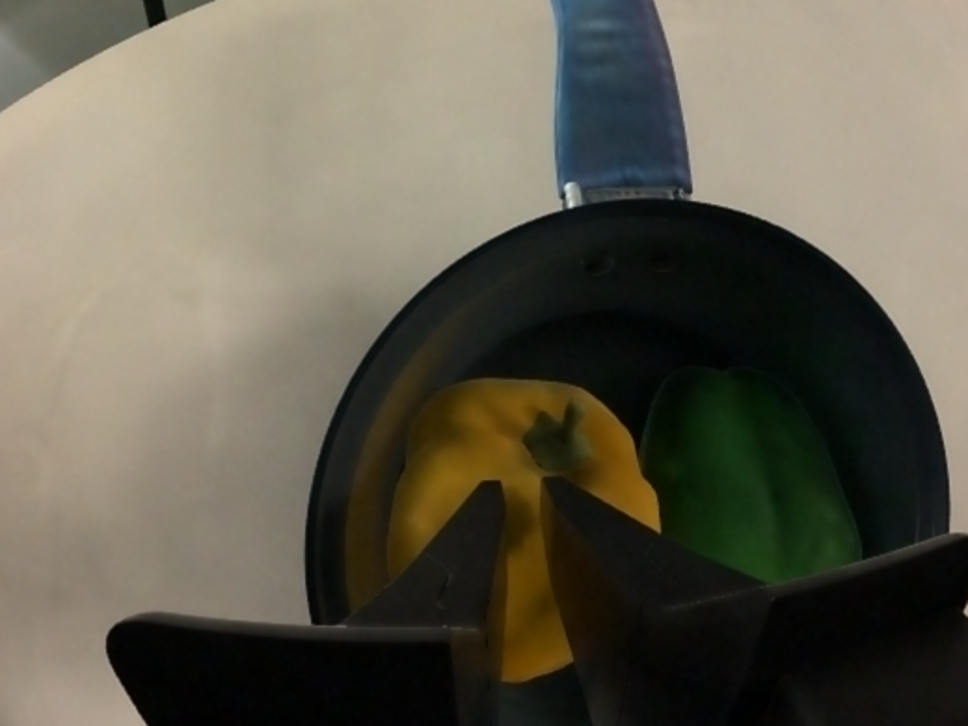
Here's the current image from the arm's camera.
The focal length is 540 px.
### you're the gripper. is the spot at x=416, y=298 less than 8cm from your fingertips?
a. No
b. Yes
b

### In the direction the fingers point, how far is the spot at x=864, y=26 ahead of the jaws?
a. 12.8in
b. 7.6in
b

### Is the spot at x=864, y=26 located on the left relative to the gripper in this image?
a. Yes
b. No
b

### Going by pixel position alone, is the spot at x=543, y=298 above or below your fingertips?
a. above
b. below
a

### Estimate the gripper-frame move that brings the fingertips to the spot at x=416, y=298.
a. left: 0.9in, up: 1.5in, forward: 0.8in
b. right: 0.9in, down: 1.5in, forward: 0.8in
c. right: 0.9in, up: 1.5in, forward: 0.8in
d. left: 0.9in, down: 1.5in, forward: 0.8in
a

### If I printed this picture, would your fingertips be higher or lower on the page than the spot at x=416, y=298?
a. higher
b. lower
b

